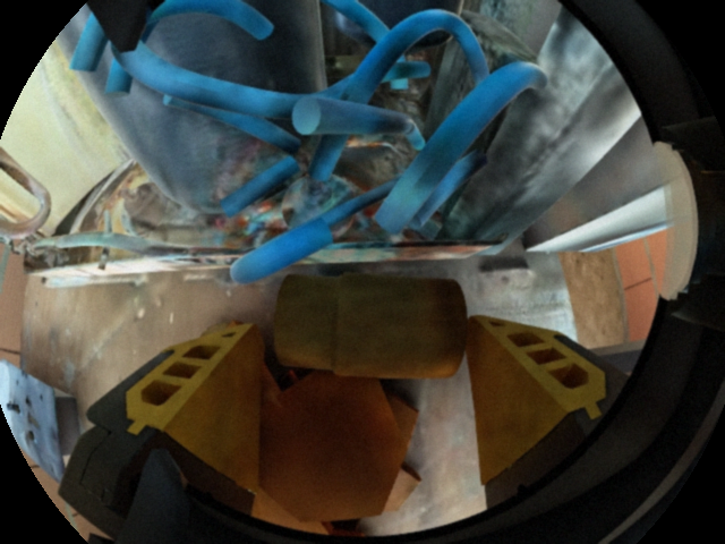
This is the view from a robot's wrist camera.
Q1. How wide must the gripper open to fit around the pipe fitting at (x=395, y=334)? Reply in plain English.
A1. Around 3.8 cm, I'd say.

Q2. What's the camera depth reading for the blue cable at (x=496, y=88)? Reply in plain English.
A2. 3.3 cm.

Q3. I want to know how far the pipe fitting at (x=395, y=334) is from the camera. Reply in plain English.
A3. It's roughly 8.5 cm from the lens.

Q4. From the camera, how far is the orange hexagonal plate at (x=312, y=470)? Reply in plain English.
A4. About 7.8 cm from the camera.

